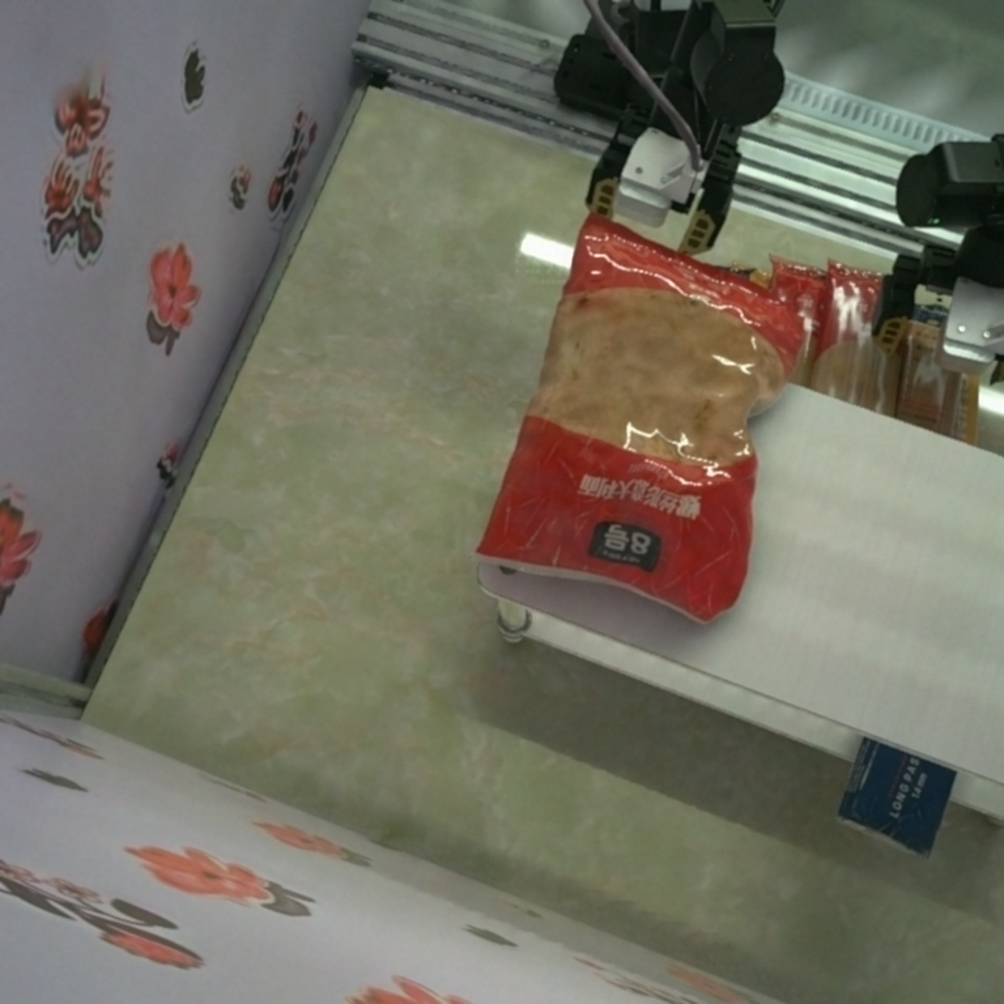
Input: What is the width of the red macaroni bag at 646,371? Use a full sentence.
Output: For the red macaroni bag at 646,371, the width is 0.142 m.
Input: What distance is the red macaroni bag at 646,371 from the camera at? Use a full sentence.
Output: The range from the camera to the red macaroni bag at 646,371 is 0.694 m.
